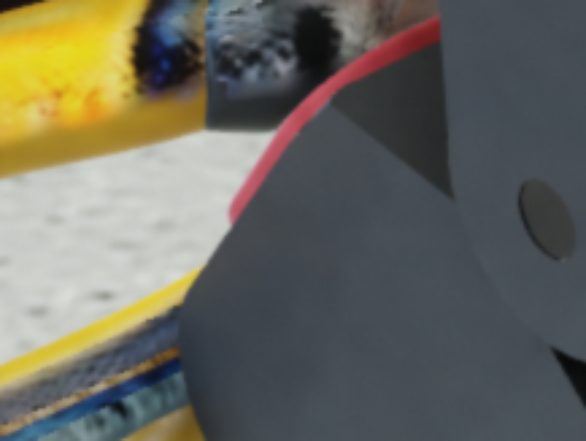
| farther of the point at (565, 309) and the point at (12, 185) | point at (12, 185) |
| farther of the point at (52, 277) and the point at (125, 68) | point at (52, 277) |
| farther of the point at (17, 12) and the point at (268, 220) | point at (17, 12) |
